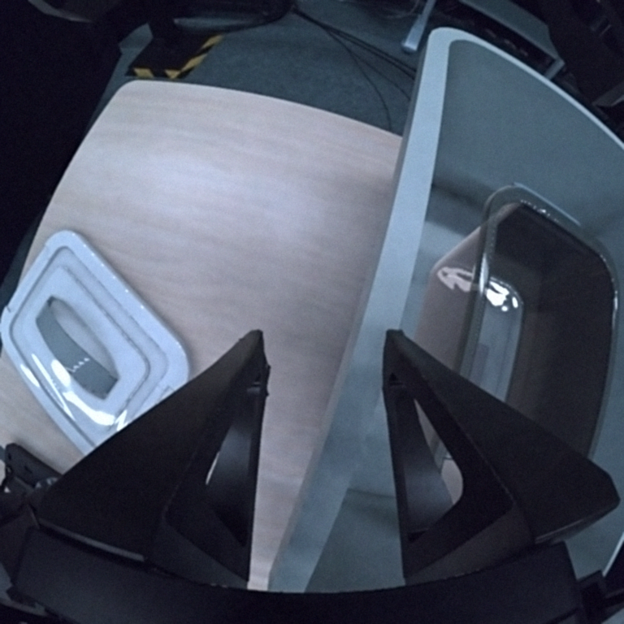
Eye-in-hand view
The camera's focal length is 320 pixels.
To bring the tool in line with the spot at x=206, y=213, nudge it left.
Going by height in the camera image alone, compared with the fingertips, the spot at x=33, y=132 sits higher.
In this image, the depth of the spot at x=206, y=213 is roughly 30.1cm.
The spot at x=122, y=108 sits 30.8cm from the camera.
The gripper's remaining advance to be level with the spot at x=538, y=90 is 15.7cm.
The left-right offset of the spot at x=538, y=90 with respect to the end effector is 17.3cm to the right.
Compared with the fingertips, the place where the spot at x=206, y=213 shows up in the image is higher.
